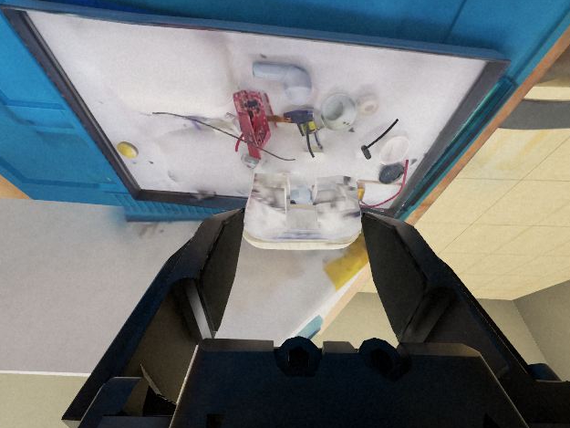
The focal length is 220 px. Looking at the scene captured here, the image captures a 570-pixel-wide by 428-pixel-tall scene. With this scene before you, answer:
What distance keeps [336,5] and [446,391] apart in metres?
0.11

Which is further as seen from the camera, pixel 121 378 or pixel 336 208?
pixel 336 208

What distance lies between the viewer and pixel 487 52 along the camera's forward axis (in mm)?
84

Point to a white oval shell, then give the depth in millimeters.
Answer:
(392, 148), 123 millimeters

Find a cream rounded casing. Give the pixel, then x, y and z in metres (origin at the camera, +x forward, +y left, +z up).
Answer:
(269,210), at (0.093, 0.006, 0.001)

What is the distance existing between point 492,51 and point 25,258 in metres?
0.28

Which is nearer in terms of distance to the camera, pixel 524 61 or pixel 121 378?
pixel 121 378

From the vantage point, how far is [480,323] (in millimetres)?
46

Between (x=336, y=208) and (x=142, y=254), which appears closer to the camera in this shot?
(x=336, y=208)

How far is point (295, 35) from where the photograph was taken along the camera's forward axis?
80 millimetres

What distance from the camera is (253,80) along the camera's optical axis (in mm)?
100

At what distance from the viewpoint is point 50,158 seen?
14.9cm

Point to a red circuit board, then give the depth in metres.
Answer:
(249, 100), 0.104 metres

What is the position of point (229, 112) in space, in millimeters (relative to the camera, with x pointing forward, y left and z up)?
(113, 28, 51)

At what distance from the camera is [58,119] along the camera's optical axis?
121 mm

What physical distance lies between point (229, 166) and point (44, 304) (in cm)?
13.3

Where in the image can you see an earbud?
(296, 83)

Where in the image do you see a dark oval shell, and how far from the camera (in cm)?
(392, 171), 13.5 cm

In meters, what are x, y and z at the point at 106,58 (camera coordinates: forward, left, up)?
(0.097, 0.076, 0.066)

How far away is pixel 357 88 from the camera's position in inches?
3.93

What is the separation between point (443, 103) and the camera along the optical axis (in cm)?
10.3

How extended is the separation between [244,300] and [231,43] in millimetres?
131
